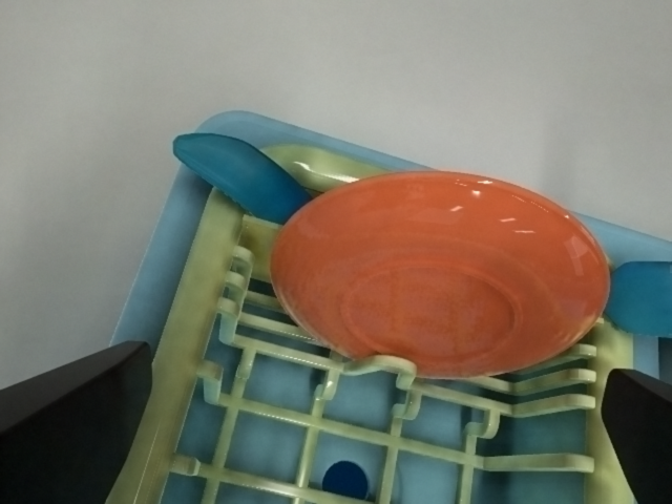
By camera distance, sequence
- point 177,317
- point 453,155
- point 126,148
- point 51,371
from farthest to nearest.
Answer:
point 453,155 → point 126,148 → point 177,317 → point 51,371

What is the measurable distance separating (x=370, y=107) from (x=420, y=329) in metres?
0.183

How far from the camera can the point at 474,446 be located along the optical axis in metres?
0.222

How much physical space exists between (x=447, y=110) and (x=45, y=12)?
0.737 feet

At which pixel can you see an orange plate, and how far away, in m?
[507, 248], 0.142 m

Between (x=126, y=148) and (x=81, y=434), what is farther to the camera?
(x=126, y=148)

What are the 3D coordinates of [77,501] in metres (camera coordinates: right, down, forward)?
(-0.037, 0.036, 0.083)

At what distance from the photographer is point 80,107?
0.941 feet

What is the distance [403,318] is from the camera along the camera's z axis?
0.565ft

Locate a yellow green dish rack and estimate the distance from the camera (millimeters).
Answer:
(171, 368), 149 millimeters

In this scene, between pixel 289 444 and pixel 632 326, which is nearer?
pixel 632 326

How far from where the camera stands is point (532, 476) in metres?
0.209

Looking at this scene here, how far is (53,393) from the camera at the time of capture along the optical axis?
0.257ft

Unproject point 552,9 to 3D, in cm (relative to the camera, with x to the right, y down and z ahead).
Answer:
(14.5, -16.2, 38.4)

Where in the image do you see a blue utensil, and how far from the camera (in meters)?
(263, 175), 0.167 meters

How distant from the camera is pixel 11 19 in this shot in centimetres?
29.6

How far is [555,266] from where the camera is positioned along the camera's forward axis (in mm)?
146

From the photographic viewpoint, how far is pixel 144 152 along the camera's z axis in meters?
0.286

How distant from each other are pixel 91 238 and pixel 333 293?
5.89 inches

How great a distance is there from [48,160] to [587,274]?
243 millimetres
